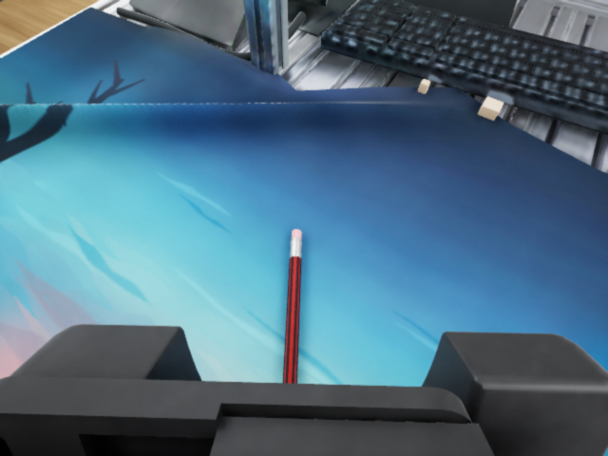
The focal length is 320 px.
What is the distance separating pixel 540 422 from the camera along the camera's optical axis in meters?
0.04

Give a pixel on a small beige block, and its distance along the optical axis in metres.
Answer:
(489, 104), 0.293 metres

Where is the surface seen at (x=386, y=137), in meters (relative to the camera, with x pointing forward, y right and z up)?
(0.286, 0.074, 0.081)

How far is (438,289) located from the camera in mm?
217

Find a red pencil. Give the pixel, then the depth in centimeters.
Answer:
[291,351], 19.1 centimeters

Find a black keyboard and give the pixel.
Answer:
(567, 77)

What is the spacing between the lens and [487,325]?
20.5cm

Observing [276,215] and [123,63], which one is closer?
[276,215]

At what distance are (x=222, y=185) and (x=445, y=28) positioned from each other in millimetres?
288

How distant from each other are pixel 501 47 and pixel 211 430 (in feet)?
1.33

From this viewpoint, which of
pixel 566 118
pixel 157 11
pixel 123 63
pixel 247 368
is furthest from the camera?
pixel 157 11

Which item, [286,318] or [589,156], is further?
[589,156]

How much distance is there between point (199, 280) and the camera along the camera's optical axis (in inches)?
8.65

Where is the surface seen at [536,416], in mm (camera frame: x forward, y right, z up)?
(42, 30, -25)

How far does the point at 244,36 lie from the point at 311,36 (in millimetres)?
76

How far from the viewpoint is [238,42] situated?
0.35 metres

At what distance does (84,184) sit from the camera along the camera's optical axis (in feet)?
0.85

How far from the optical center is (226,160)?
0.27 meters

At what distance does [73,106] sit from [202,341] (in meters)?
0.24

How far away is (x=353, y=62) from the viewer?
1.137 ft
